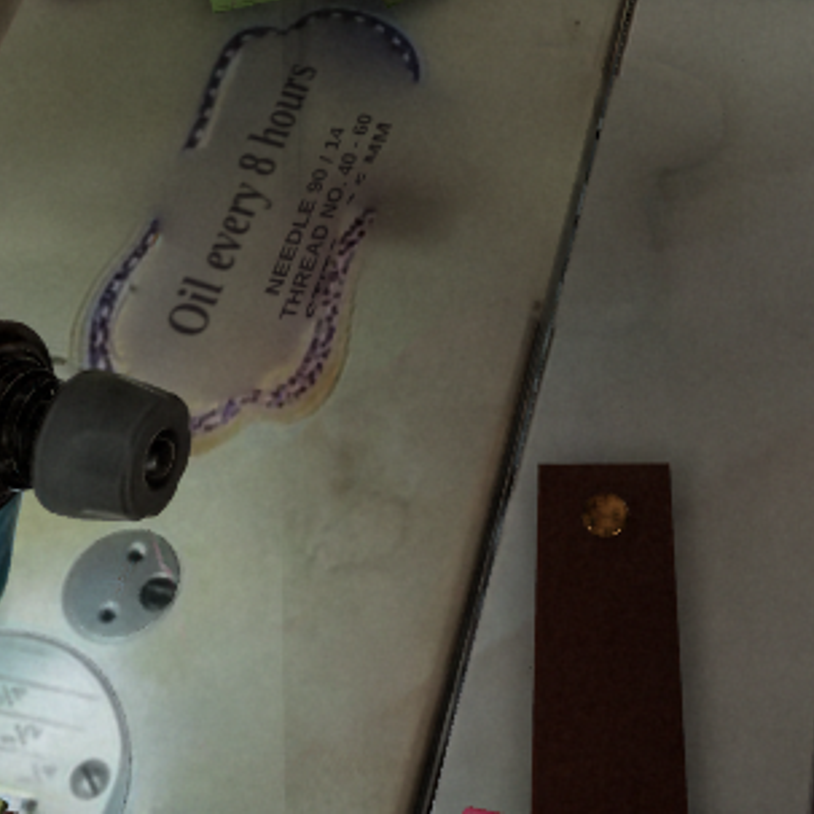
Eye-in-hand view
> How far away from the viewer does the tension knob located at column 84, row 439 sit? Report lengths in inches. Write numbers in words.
five inches
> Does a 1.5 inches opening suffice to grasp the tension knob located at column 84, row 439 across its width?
yes
